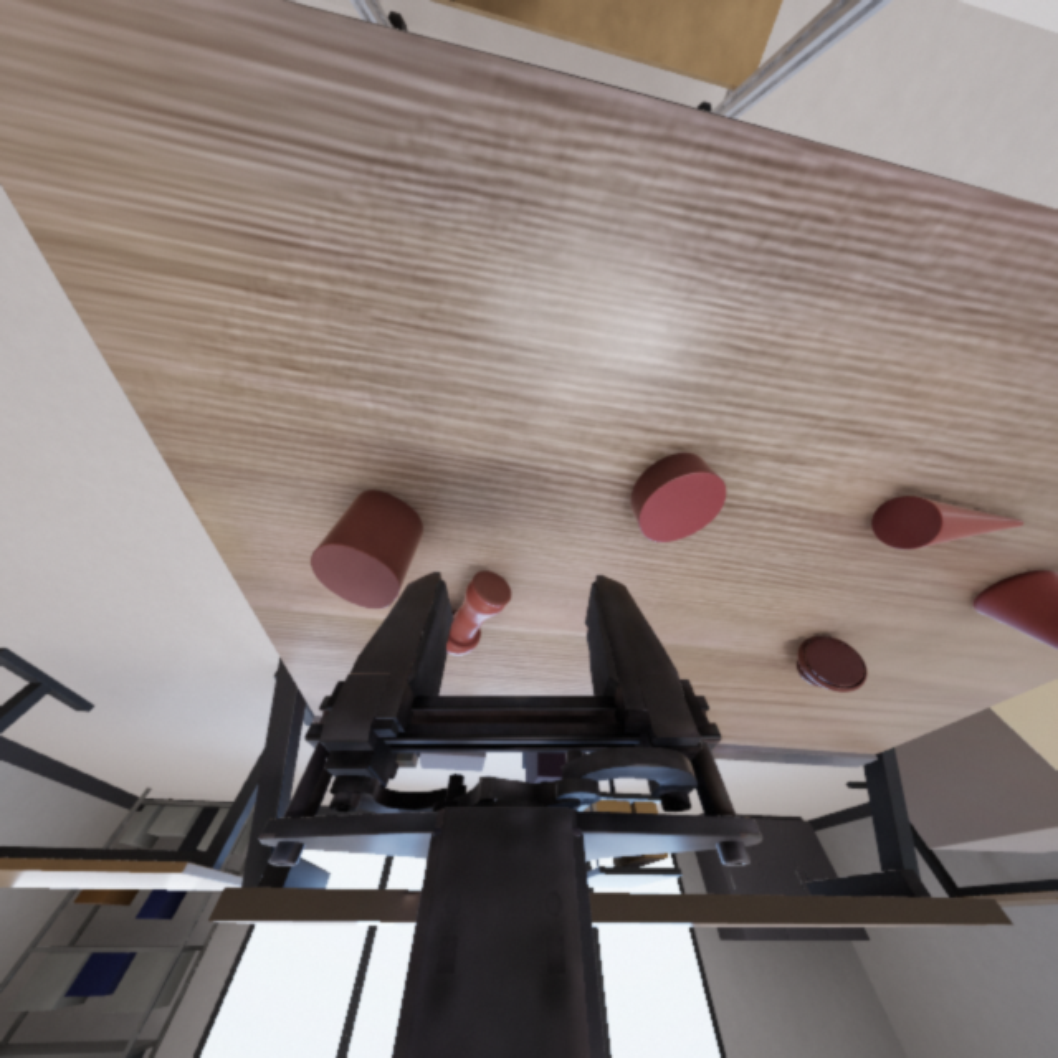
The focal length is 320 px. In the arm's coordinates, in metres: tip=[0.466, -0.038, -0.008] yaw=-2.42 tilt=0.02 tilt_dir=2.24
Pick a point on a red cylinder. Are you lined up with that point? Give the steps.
Red cylinder: pixel (356, 571)
Going straight down, the gripper lands at: (521, 509)
Gap right in the picture ≈ -0.068 m
Gap up in the picture ≈ -0.003 m
Picture right, in the arm's axes = (cos(yaw), sin(yaw)) = (cos(-2.42), sin(-2.42)) = (-0.751, -0.661)
Picture up, in the arm's axes = (-sin(yaw), cos(yaw)) = (0.661, -0.751)
Move = gap right × picture right + gap up × picture up = -0.068 × (-0.751, -0.661) + (-0.003) × (0.661, -0.751) = (0.049, 0.047) m
New position = tip + move = (0.466, -0.038) + (0.049, 0.047) = (0.515, 0.009) m
Length of the move = √(0.049² + 0.047²) = 0.068 m
Lined up (within 0.02 m)? 0.068 ≥ 0.02, so no
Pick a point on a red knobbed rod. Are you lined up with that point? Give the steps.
Red knobbed rod: pixel (486, 595)
Going straight down, the gripper lands at: (521, 509)
Gap right in the picture ≈ -0.019 m
Gap up in the picture ≈ -0.042 m
Picture right, in the arm's axes = (cos(yaw), sin(yaw)) = (cos(-2.42), sin(-2.42)) = (-0.751, -0.661)
Picture up, in the arm's axes = (-sin(yaw), cos(yaw)) = (0.661, -0.751)
Move = gap right × picture right + gap up × picture up = -0.019 × (-0.751, -0.661) + (-0.042) × (0.661, -0.751) = (-0.013, 0.044) m
New position = tip + move = (0.466, -0.038) + (-0.013, 0.044) = (0.453, 0.006) m
Length of the move = √((-0.013)² + 0.044²) = 0.046 m
Lined up (within 0.02 m)? 0.046 ≥ 0.02, so no
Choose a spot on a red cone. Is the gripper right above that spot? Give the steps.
Red cone: pixel (898, 526)
Going straight down, the gripper lands at: (521, 509)
Gap right in the picture ≈ 0.179 m
Gap up in the picture ≈ 0.000 m
Picture right, in the arm's axes = (cos(yaw), sin(yaw)) = (cos(-2.42), sin(-2.42)) = (-0.751, -0.661)
Picture up, in the arm's axes = (-sin(yaw), cos(yaw)) = (0.661, -0.751)
Move = gap right × picture right + gap up × picture up = 0.179 × (-0.751, -0.661) + 0.000 × (0.661, -0.751) = (-0.134, -0.118) m
New position = tip + move = (0.466, -0.038) + (-0.134, -0.118) = (0.332, -0.156) m
Length of the move = √((-0.134)² + (-0.118)²) = 0.179 m
Lined up (within 0.02 m)? 0.179 ≥ 0.02, so no
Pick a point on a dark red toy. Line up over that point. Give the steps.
Dark red toy: pixel (847, 670)
Going straight down, the gripper lands at: (521, 509)
Gap right in the picture ≈ 0.212 m
Gap up in the picture ≈ -0.109 m
Picture right, in the arm's axes = (cos(yaw), sin(yaw)) = (cos(-2.42), sin(-2.42)) = (-0.751, -0.661)
Picture up, in the arm's axes = (-sin(yaw), cos(yaw)) = (0.661, -0.751)
Move = gap right × picture right + gap up × picture up = 0.212 × (-0.751, -0.661) + (-0.109) × (0.661, -0.751) = (-0.231, -0.058) m
New position = tip + move = (0.466, -0.038) + (-0.231, -0.058) = (0.235, -0.096) m
Length of the move = √((-0.231)² + (-0.058)²) = 0.238 m
Lined up to begin with (within 0.02 m)? 0.238 ≥ 0.02, so no
